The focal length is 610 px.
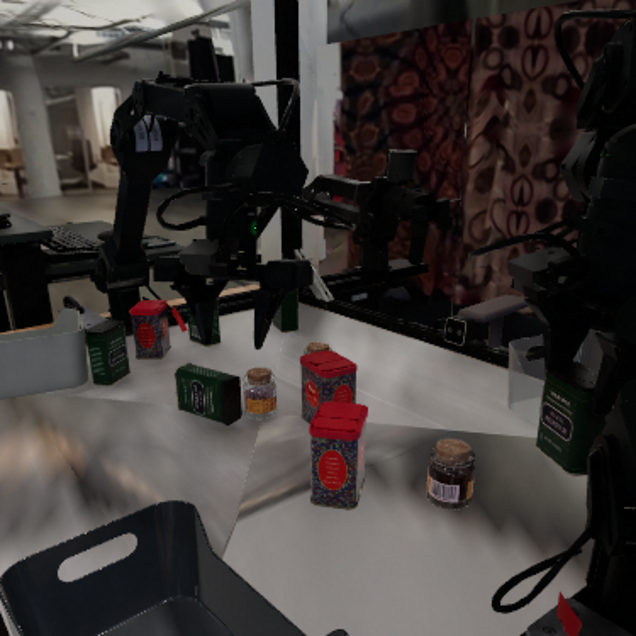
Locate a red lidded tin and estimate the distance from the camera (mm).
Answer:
(348, 423), 549 mm

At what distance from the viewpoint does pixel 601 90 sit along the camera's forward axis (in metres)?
0.472

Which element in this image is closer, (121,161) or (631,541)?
(631,541)

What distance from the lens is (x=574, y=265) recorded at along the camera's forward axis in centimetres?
45.6

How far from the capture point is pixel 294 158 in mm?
601

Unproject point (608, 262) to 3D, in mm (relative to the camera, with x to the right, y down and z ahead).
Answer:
(215, -39, 480)

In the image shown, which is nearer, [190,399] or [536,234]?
[536,234]

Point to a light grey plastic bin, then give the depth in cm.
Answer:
(44, 351), 80.1 cm

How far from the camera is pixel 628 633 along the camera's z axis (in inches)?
15.34

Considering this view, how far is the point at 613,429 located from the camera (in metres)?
0.408

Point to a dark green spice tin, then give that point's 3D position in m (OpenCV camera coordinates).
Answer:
(199, 387), at (-0.146, 0.086, 0.724)

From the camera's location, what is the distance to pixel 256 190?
58.8 cm

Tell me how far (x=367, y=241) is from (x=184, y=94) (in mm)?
780

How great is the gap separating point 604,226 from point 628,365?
107 mm

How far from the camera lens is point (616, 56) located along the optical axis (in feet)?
1.494

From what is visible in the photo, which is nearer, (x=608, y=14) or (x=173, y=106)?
(x=608, y=14)

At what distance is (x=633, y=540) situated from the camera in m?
0.367

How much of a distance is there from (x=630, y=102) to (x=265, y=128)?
34.5 cm

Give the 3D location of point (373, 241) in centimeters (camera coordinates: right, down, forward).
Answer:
(12.2, -16.7, 141.9)

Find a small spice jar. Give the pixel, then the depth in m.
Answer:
[460, 470], 0.544 m

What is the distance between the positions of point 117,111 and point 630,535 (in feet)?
2.462
